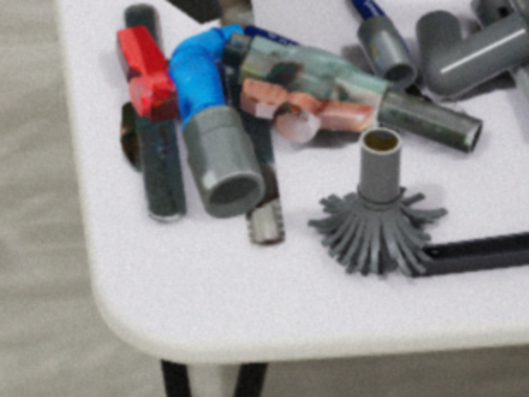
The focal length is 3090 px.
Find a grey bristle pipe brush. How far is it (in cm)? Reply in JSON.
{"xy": [376, 201], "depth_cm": 160.7}
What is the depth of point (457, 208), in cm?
166.5
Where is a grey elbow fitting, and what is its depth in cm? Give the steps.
Location: (478, 52)
Opposite edges: (421, 64), (519, 15)
Apparent size = √((519 − 421)² + (64 − 15)²) = 110 px
Real size ≈ 6.2 cm
Distance = focal length × real size ÷ apparent size = 3090 × 6.2 ÷ 110 = 174.2 cm
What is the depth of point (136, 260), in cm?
162.8
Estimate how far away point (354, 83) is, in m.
1.691
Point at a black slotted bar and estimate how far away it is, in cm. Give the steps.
Location: (497, 246)
Opposite edges: (517, 234), (522, 266)
Apparent size = √((522 − 517)² + (266 − 234)²) = 32 px
Real size ≈ 1.7 cm
Distance = focal length × real size ÷ apparent size = 3090 × 1.7 ÷ 32 = 164.2 cm
